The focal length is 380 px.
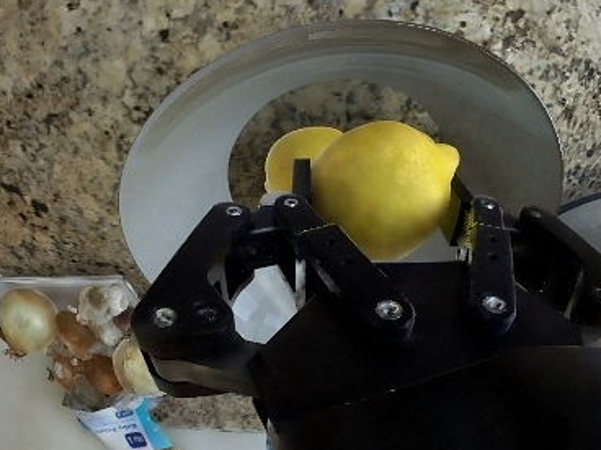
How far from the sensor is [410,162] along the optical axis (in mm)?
131

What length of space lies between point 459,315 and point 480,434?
0.169 ft

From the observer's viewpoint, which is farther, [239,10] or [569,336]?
[239,10]

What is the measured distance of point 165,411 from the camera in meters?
0.534

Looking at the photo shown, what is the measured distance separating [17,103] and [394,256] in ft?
1.104

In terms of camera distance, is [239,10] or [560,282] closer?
[560,282]

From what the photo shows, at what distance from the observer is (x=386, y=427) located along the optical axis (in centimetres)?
4.3

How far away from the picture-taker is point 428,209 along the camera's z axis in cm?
13.3

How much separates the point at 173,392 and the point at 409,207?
97mm

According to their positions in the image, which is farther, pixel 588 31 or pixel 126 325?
pixel 126 325

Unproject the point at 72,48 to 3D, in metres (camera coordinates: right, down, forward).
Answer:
(-0.179, -0.131, 0.231)

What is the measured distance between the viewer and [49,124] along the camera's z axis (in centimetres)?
27.6

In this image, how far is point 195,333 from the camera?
77 mm

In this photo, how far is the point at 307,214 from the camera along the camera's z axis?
117 mm

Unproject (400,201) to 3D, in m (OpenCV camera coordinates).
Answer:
(0.036, -0.008, 0.130)

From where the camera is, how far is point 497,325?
73 millimetres

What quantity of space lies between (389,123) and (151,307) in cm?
11.1
